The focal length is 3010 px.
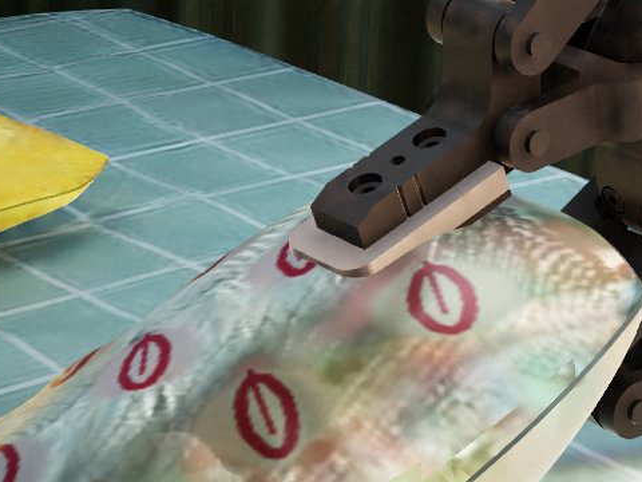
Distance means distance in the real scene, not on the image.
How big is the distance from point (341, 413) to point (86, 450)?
0.044m

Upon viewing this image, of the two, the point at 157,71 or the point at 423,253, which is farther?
the point at 157,71

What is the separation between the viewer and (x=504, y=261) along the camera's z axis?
540 mm

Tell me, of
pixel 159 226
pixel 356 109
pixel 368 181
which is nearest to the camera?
pixel 368 181

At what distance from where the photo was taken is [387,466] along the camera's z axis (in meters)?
0.508

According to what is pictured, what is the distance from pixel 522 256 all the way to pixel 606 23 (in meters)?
0.061

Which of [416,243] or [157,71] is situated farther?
[157,71]

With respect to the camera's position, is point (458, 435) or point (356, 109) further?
point (356, 109)

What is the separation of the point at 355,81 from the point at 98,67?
0.469m

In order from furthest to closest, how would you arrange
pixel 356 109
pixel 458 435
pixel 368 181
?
pixel 356 109
pixel 368 181
pixel 458 435

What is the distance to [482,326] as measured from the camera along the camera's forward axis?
0.526 meters

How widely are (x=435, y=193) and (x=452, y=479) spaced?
6.1 cm

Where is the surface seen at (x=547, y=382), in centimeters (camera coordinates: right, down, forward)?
(3.9, 2.4, 52.0)

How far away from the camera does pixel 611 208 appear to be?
60.0cm

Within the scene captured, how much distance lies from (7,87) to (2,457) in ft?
1.808

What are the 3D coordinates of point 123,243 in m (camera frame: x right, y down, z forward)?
(-0.060, 0.001, 0.920)

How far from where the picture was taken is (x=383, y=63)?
61.37 inches

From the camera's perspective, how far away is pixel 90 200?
37.62 inches

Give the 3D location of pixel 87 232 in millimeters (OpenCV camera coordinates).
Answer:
(-72, -3, 928)

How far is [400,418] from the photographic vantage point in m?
0.513

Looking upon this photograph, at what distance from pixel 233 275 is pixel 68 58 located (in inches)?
21.97

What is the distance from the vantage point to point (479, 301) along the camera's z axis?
0.531 metres

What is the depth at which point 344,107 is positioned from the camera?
1058 mm
